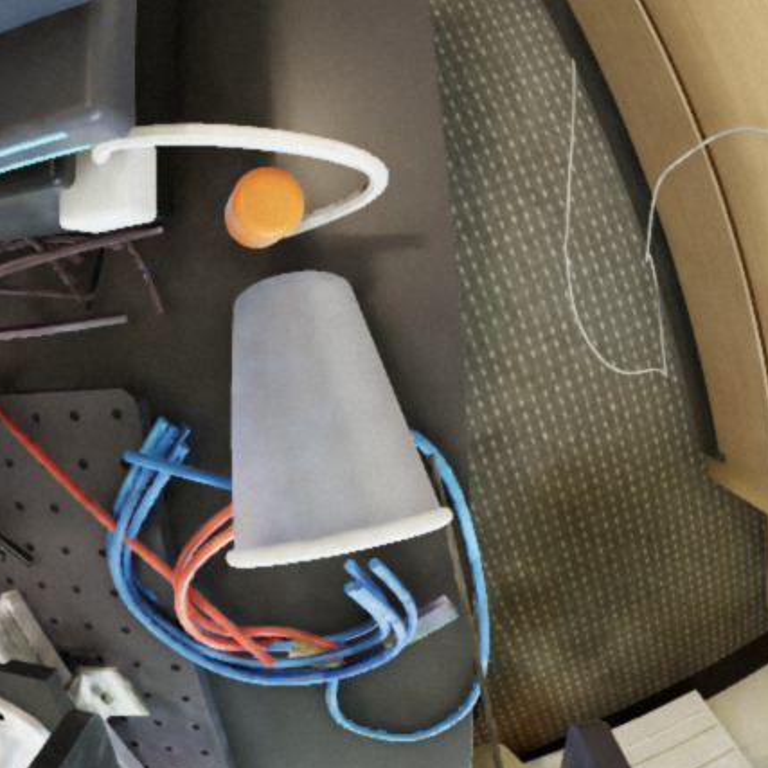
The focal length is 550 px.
In the end effector frame, the vertical misalignment between the approach axis and the plastic cup at (346, 457) is 33 mm up.
Relative to the gripper, the cable hank at (189, 567) is on the left.
Relative to the jaws, the side-to-side position of point (45, 536) is 174 mm to the left.
In the left-right direction, point (132, 18) is displaced from the claw by 63 mm to the left.
